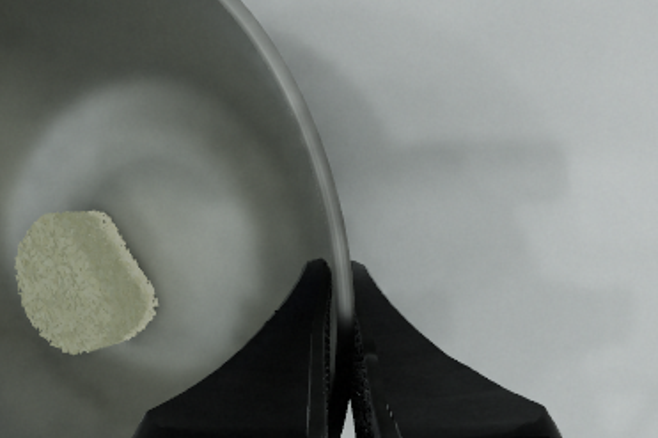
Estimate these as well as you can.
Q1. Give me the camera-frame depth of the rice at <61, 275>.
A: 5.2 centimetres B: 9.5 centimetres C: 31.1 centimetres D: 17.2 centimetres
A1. D

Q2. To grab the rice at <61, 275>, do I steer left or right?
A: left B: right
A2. A

